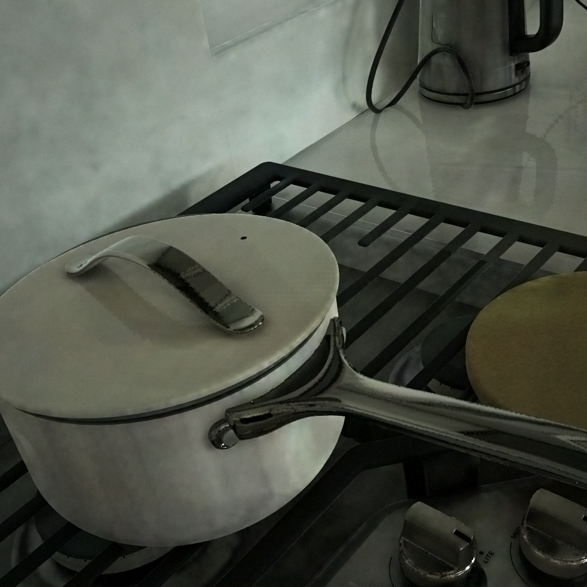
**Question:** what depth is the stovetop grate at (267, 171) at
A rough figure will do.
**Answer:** 84 centimeters

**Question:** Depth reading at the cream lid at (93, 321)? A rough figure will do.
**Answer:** 43 centimeters

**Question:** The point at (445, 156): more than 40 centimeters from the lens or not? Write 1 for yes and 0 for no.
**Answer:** 1

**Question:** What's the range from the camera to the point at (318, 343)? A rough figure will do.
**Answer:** 42 centimeters

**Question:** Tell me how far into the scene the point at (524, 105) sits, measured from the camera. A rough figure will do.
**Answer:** 101 centimeters

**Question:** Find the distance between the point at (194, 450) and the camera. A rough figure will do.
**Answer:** 39 centimeters

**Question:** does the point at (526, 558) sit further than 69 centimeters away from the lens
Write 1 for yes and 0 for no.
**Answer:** 0

